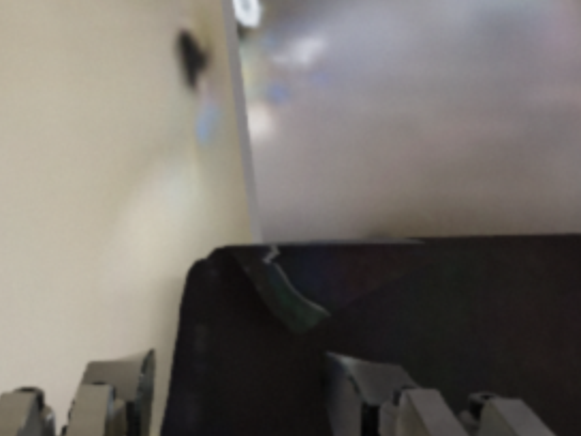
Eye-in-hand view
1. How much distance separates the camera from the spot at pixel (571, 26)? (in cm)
The depth is 30.4 cm.
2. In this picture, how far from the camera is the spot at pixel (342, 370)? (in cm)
About 19.5 cm.
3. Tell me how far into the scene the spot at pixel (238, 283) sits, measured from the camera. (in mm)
Maybe 245 mm.
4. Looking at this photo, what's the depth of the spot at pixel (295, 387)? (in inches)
Estimated at 9.3 in.
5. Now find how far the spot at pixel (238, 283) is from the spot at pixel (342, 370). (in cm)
Just about 5.8 cm.
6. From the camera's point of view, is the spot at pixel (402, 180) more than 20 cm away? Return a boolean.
true
